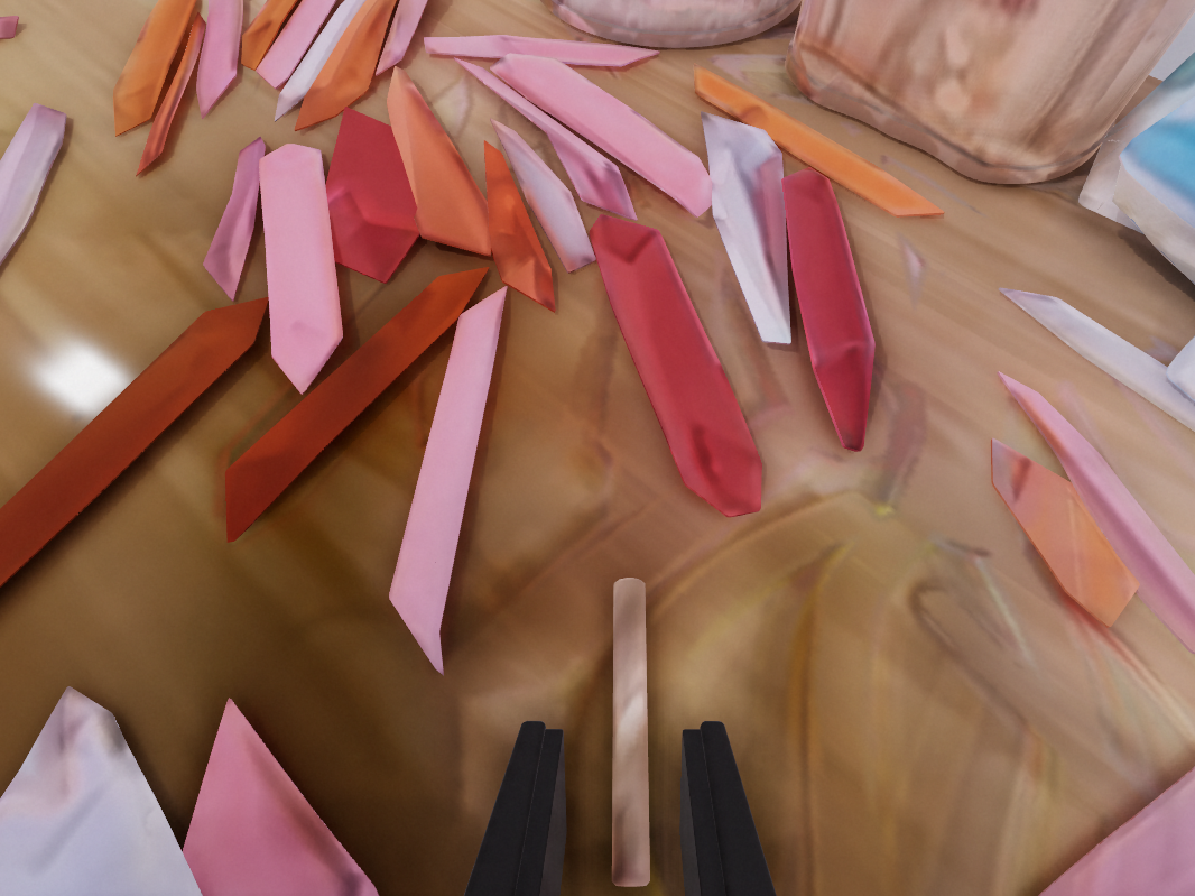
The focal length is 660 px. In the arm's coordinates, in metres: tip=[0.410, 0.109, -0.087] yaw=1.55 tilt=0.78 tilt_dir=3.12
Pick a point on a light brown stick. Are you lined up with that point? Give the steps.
Light brown stick: at (627, 645)
Spot straight below the gripper: (623, 782)
Gap right in the picture ≈ 0.000 m
Gap up in the picture ≈ 0.025 m
Picture right, in the arm's axes = (cos(yaw), sin(yaw)) = (cos(1.55), sin(1.55)) = (0.021, 1.000)
Picture up, in the arm's axes = (-sin(yaw), cos(yaw)) = (-1.000, 0.021)
Move = gap right × picture right + gap up × picture up = 0.000 × (0.021, 1.000) + 0.025 × (-1.000, 0.021) = (-0.025, 0.001) m
Goal = tip + move = (0.410, 0.109) + (-0.025, 0.001) = (0.385, 0.110) m
Length of the move = √((-0.025)² + 0.001²) = 0.025 m
Lined up (within 0.02 m)? 0.025 ≥ 0.02, so no
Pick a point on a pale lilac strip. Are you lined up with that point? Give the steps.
Pale lilac strip: at (39, 129)
Spot straight below the gripper: (623, 782)
Gap right in the picture ≈ -0.195 m
Gap up in the picture ≈ 0.194 m
Picture right, in the arm's axes = (cos(yaw), sin(yaw)) = (cos(1.55), sin(1.55)) = (0.021, 1.000)
Picture up, in the arm's axes = (-sin(yaw), cos(yaw)) = (-1.000, 0.021)
Move = gap right × picture right + gap up × picture up = -0.195 × (0.021, 1.000) + 0.194 × (-1.000, 0.021) = (-0.198, -0.191) m
Goal = tip + move = (0.410, 0.109) + (-0.198, -0.191) = (0.212, -0.082) m
Length of the move = √((-0.198)² + (-0.191)²) = 0.275 m
Lined up (within 0.02 m)? 0.275 ≥ 0.02, so no
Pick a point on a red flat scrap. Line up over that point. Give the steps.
Red flat scrap: at (370, 176)
Spot straight below the gripper: (623, 782)
Gap right in the picture ≈ -0.081 m
Gap up in the picture ≈ 0.170 m
Picture right, in the arm's axes = (cos(yaw), sin(yaw)) = (cos(1.55), sin(1.55)) = (0.021, 1.000)
Picture up, in the arm's axes = (-sin(yaw), cos(yaw)) = (-1.000, 0.021)
Move = gap right × picture right + gap up × picture up = -0.081 × (0.021, 1.000) + 0.170 × (-1.000, 0.021) = (-0.172, -0.077) m
Goal = tip + move = (0.410, 0.109) + (-0.172, -0.077) = (0.238, 0.032) m
Length of the move = √((-0.172)² + (-0.077)²) = 0.188 m
Lined up before moving (within 0.02 m)? 0.188 ≥ 0.02, so no
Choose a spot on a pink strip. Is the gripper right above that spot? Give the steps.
Pink strip: at (476, 359)
Spot straight below the gripper: (623, 782)
Gap right in the picture ≈ -0.039 m
Gap up in the picture ≈ 0.099 m
Picture right, in the arm's axes = (cos(yaw), sin(yaw)) = (cos(1.55), sin(1.55)) = (0.021, 1.000)
Picture up, in the arm's axes = (-sin(yaw), cos(yaw)) = (-1.000, 0.021)
Move = gap right × picture right + gap up × picture up = -0.039 × (0.021, 1.000) + 0.099 × (-1.000, 0.021) = (-0.100, -0.037) m
Goal = tip + move = (0.410, 0.109) + (-0.100, -0.037) = (0.310, 0.072) m
Length of the move = √((-0.100)² + (-0.037)²) = 0.107 m
Lined up (within 0.02 m)? 0.107 ≥ 0.02, so no
